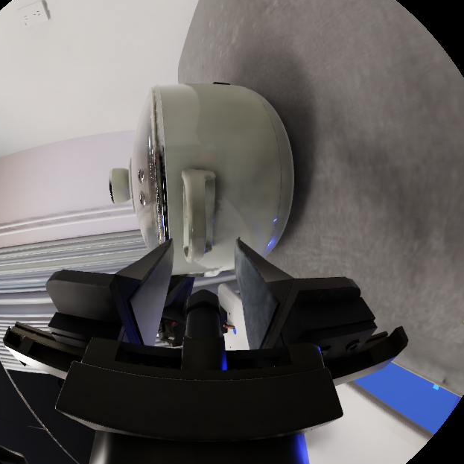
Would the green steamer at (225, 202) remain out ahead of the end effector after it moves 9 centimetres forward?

Nope.

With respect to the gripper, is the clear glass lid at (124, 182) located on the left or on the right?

Left.

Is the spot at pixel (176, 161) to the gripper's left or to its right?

Left.

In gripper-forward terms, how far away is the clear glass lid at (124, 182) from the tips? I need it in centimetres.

11.4 centimetres.

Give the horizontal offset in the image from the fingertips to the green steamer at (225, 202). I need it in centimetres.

1.6 centimetres right.

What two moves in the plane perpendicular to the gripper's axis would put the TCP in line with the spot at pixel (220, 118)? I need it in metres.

0.012 metres right and 0.082 metres up.

